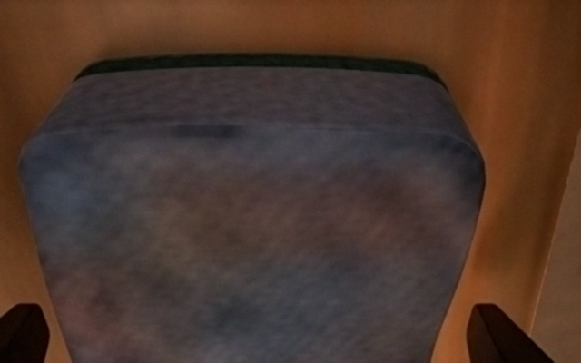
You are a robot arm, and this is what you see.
left or right from the gripper to the spot at (489, 102) = Right
sideways move to the spot at (519, 6) = Right by 0.044 m
approach-axis distance from the fingertips to the spot at (497, 203) = 0.012 m
